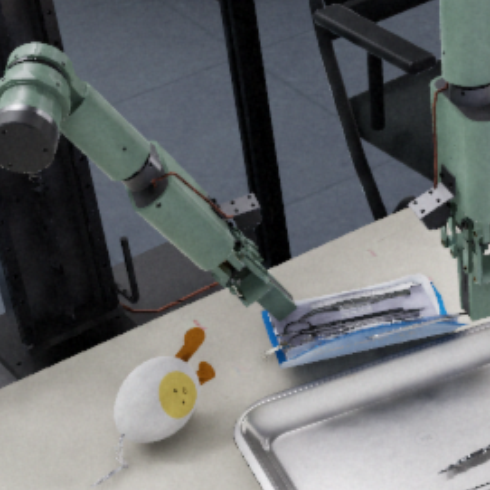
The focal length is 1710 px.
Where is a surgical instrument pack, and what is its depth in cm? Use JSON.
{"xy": [431, 306], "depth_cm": 165.0}
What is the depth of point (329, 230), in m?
3.165
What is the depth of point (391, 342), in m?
1.595
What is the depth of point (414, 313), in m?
1.640
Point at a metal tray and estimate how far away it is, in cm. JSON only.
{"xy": [371, 442], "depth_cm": 149.0}
